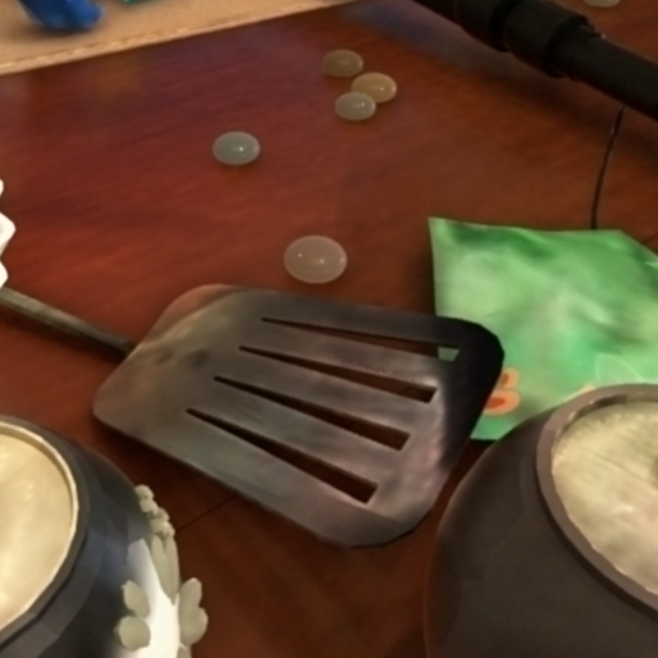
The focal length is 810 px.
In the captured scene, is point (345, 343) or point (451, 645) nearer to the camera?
point (451, 645)

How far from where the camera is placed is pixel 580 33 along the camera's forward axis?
32.8 cm

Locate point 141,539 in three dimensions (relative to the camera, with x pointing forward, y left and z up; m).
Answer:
(0.115, 0.027, -0.029)

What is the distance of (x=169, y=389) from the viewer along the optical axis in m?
0.196

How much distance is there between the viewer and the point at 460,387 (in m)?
0.174

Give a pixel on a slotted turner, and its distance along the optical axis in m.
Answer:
(159, 407), 0.191 m

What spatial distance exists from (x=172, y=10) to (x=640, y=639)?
40.0cm

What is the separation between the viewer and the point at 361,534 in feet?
0.479

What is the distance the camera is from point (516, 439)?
0.128m

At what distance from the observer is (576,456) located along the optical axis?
0.120m

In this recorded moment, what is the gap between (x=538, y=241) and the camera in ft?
0.798

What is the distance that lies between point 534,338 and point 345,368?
5.0 centimetres

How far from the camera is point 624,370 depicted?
0.652ft

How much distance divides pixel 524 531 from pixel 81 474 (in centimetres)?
6.0

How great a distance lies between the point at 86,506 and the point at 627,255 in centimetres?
18.4

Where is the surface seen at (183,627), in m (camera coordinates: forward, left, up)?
(0.120, 0.021, -0.043)
